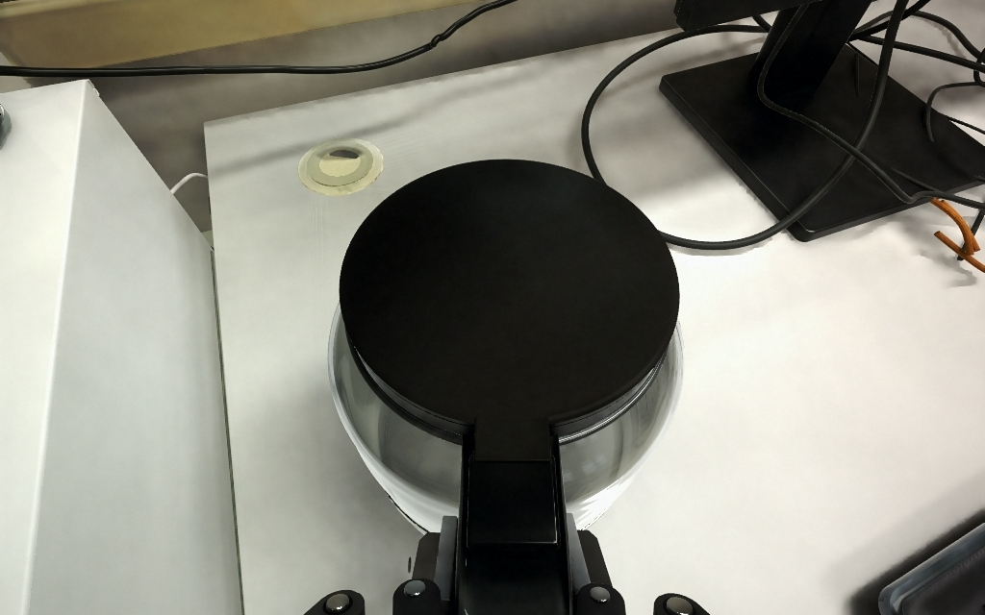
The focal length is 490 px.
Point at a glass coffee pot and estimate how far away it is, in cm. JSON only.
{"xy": [551, 324], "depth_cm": 15.7}
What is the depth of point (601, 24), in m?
0.604
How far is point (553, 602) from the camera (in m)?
0.121
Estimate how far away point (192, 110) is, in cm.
51.2
